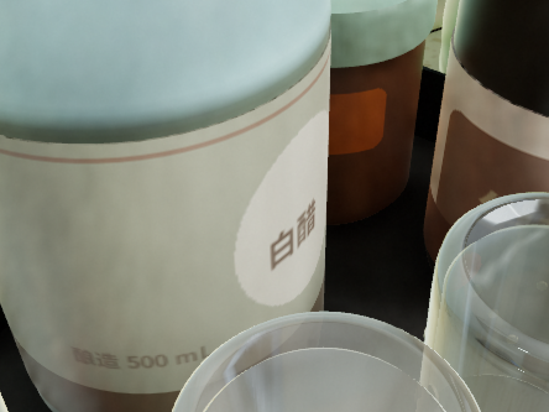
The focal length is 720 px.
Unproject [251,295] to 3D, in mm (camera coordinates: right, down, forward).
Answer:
(-5, 19, 155)

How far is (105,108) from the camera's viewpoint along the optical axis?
118mm

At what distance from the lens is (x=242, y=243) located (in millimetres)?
145

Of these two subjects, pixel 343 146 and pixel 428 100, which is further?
pixel 428 100

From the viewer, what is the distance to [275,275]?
0.16m

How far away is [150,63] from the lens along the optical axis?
0.378 feet

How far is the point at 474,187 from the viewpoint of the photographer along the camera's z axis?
0.18 metres

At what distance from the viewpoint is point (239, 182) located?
135 millimetres

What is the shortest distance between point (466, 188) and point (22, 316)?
4.36 inches

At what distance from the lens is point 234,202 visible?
0.14m

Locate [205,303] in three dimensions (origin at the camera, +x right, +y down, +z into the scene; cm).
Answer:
(-1.4, 2.0, 15.0)

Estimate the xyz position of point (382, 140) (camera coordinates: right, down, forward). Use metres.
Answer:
(0.035, -0.021, 0.233)

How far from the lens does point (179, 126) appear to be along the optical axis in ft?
0.40

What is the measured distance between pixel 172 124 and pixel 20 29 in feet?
0.09

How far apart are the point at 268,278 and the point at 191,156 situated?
0.134 feet

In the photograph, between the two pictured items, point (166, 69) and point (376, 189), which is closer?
point (166, 69)

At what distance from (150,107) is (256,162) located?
0.082 ft

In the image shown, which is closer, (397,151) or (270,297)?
(270,297)

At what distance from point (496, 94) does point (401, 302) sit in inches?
3.61

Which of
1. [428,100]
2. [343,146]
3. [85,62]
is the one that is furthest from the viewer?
[428,100]

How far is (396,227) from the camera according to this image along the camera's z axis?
0.25 m

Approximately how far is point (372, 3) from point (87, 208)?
111 mm

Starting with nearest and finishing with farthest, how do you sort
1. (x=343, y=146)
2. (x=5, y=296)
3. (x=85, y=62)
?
1. (x=85, y=62)
2. (x=5, y=296)
3. (x=343, y=146)
